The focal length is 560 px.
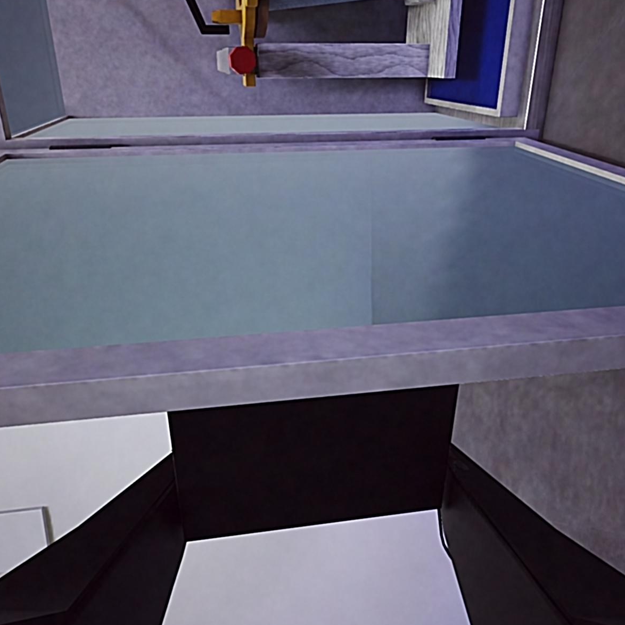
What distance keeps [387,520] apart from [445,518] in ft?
2.534

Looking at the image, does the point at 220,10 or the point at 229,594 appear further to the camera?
the point at 229,594

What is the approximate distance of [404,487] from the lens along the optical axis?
0.117 metres

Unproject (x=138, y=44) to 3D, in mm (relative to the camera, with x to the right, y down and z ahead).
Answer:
(-126, -194, 402)

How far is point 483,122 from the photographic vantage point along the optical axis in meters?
0.377

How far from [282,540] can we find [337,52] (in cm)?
68.4

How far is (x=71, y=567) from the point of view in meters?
0.086

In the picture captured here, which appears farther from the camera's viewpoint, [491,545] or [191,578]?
[191,578]

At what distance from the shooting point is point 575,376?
0.318m

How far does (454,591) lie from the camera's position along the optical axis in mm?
890

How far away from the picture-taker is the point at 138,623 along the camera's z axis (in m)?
0.098

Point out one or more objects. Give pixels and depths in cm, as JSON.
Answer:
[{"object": "red cylinder", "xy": [241, 62], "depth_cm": 31.0}]

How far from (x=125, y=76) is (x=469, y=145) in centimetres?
25.9

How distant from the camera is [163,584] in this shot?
108mm

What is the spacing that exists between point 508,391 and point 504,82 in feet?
0.672

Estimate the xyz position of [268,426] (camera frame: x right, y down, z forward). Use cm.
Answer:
(-0.8, 2.1, 10.4)

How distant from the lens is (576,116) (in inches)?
11.81
